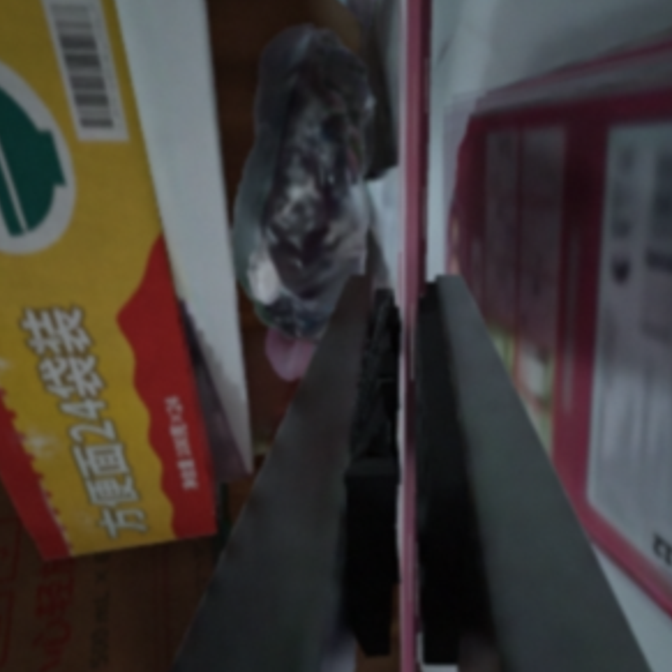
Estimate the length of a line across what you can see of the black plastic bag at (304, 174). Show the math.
Actual size ≈ 22.2 cm
Edge pixels: (289, 339), (318, 30)
Size in pixels = √((318 − 289)² + (339 − 30)²) = 310 px
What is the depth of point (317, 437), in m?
0.046
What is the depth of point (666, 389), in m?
0.150
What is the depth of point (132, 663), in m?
0.510
